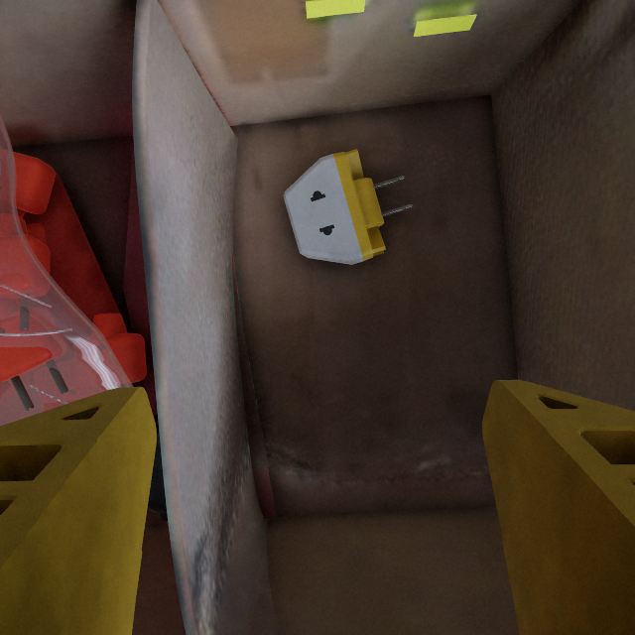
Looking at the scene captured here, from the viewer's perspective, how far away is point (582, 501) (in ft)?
0.200

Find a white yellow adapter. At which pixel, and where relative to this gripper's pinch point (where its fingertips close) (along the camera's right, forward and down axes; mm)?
[330,192], offset (6, 170, -81)

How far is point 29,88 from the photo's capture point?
0.228 meters

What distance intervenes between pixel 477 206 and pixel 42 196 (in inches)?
9.61

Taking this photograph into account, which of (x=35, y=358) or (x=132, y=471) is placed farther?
(x=35, y=358)

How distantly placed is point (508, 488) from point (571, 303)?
166 millimetres

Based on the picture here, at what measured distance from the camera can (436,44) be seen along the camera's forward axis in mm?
218

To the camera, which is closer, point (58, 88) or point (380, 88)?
point (58, 88)

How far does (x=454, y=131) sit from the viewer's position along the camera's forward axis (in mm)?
293

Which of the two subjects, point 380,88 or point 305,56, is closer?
point 305,56

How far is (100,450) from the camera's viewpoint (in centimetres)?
7.0

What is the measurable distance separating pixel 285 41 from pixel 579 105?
12.2 centimetres

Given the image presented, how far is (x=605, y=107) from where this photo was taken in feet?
0.605

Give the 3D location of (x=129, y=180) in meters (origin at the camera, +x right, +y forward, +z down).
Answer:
(-0.114, 0.303, -0.083)

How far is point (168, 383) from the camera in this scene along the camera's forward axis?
16.9 cm

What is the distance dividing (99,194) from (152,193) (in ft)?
0.535

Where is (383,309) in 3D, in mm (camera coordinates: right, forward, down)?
(40, 300, -5)

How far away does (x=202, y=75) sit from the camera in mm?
226
